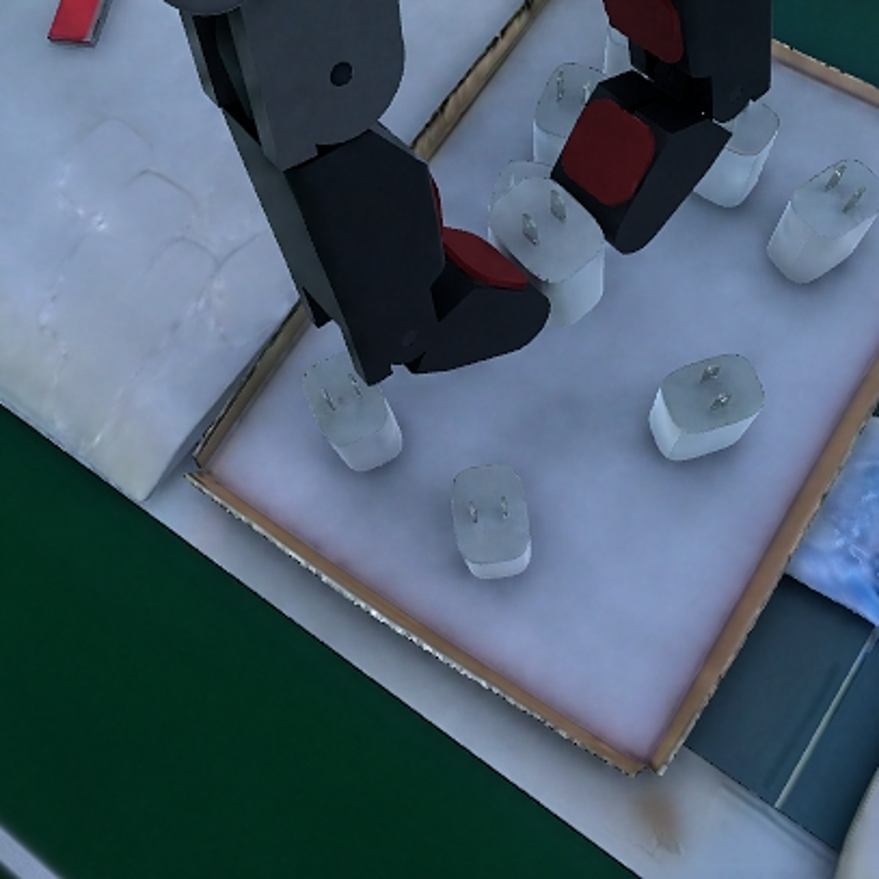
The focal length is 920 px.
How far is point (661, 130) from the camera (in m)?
0.308
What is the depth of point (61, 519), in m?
0.463
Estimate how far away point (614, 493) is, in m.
0.424
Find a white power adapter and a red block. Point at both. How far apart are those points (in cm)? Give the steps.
White power adapter: pixel (480, 538), depth ≈ 37.4 cm
Red block: pixel (76, 16), depth ≈ 52.0 cm
Offset across the image ≈ 35.7 cm
Depth offset = 52.0 - 37.4 = 14.6 cm
Total distance = sqrt(offset across the image^2 + depth offset^2) = sqrt(35.7^2 + 14.6^2) = 38.6 cm
